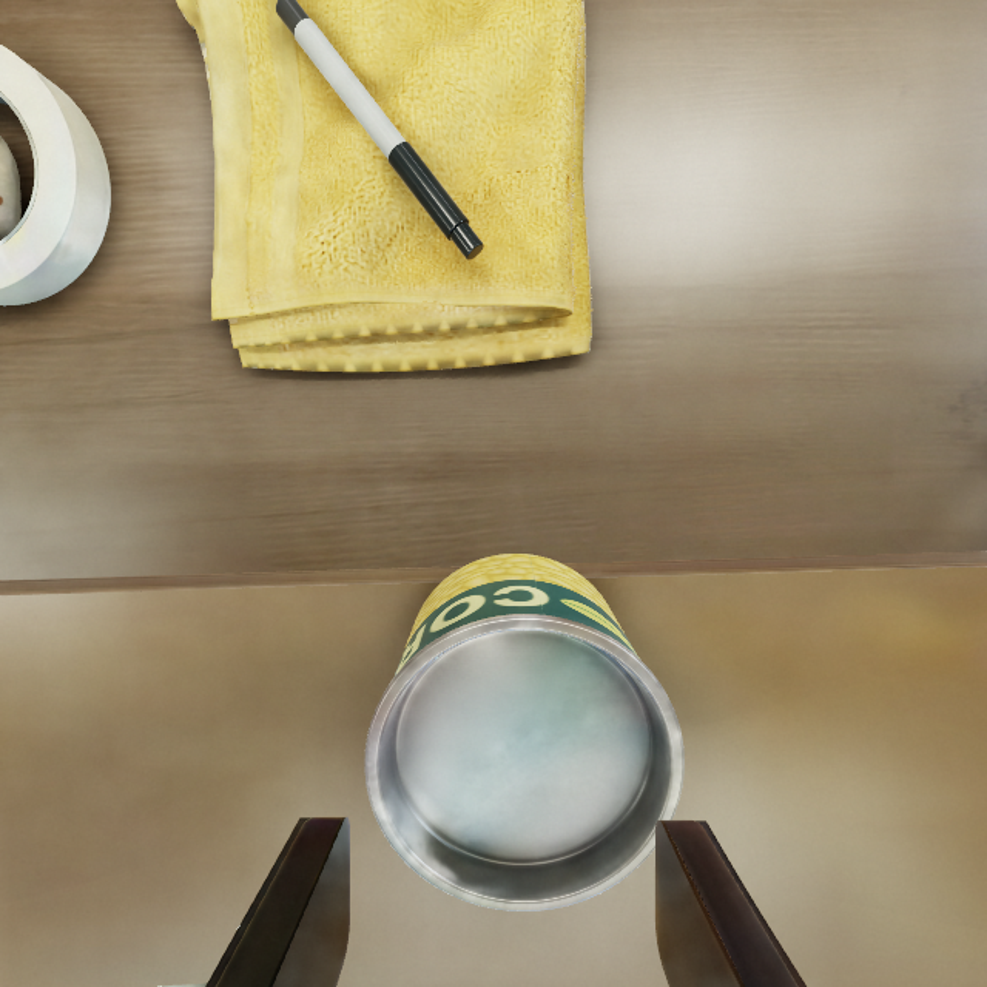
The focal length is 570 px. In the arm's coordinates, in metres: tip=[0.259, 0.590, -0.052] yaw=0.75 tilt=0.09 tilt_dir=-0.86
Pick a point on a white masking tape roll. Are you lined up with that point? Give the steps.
White masking tape roll: at (56, 245)
Spot straight below the gripper: (500, 747)
Error right in the picture ≈ -0.202 m
Error up in the picture ≈ 0.150 m
Picture right, in the arm's axes = (cos(yaw), sin(yaw)) = (cos(0.75), sin(0.75)) = (0.732, 0.682)
Picture up, in the arm's axes = (-sin(yaw), cos(yaw)) = (-0.682, 0.732)
Move = error right × picture right + error up × picture up = -0.202 × (0.732, 0.682) + 0.150 × (-0.682, 0.732) = (-0.250, -0.028) m
Goal = tip + move = (0.259, 0.590) + (-0.250, -0.028) = (0.009, 0.562) m
Length of the move = √((-0.250)² + (-0.028)²) = 0.252 m
Lined up (within 0.02 m)? 0.252 ≥ 0.02, so no
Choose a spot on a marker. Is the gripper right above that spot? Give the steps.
Marker: at (307, 34)
Spot straight below the gripper: (500, 747)
Error right in the picture ≈ -0.082 m
Error up in the picture ≈ 0.233 m
Picture right, in the arm's axes = (cos(yaw), sin(yaw)) = (cos(0.75), sin(0.75)) = (0.732, 0.682)
Picture up, in the arm's axes = (-sin(yaw), cos(yaw)) = (-0.682, 0.732)
Move = error right × picture right + error up × picture up = -0.082 × (0.732, 0.682) + 0.233 × (-0.682, 0.732) = (-0.219, 0.115) m
Goal = tip + move = (0.259, 0.590) + (-0.219, 0.115) = (0.040, 0.705) m
Length of the move = √((-0.219)² + 0.115²) = 0.247 m
Lined up (within 0.02 m)? 0.247 ≥ 0.02, so no
